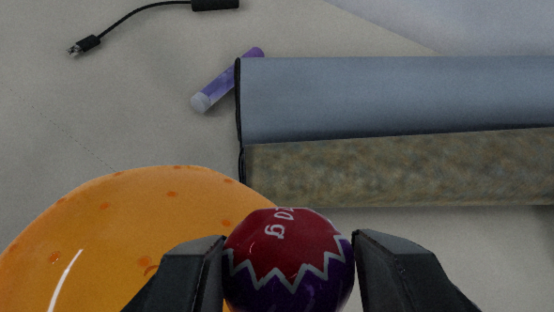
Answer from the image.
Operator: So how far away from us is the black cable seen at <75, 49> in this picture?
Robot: 0.614 m
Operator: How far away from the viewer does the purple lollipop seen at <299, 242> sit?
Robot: 0.092 m
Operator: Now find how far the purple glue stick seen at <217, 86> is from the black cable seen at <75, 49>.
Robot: 0.194 m
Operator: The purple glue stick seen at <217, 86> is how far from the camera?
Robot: 0.566 m
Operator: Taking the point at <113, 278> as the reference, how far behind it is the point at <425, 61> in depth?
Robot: 0.303 m
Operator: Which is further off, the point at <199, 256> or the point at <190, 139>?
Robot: The point at <190, 139>
